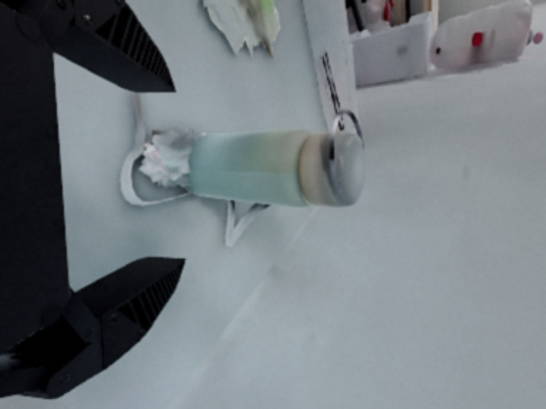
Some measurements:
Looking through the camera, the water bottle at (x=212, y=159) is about 29 cm away.
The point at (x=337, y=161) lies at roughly 21 cm from the camera.
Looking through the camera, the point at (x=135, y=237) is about 30 cm away.
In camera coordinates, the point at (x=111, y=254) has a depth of 28 cm.
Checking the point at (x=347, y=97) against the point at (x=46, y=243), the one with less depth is the point at (x=46, y=243).
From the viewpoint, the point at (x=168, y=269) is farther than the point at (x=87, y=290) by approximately 2 cm.
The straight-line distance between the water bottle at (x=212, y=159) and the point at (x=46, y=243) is 22 cm.
